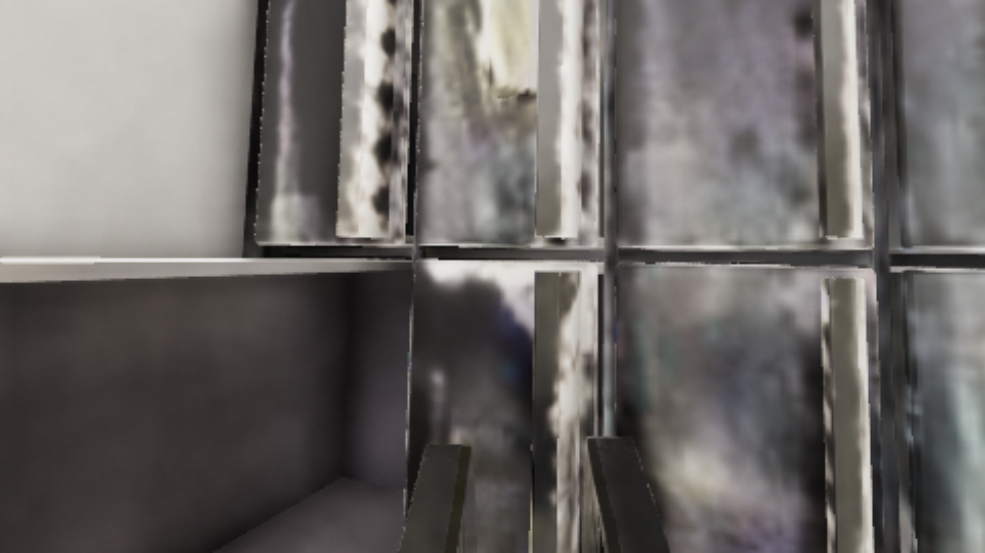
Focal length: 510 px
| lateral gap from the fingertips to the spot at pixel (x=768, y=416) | 40 mm to the right. |
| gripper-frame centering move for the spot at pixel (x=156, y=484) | 74 mm to the left, 15 mm down. |
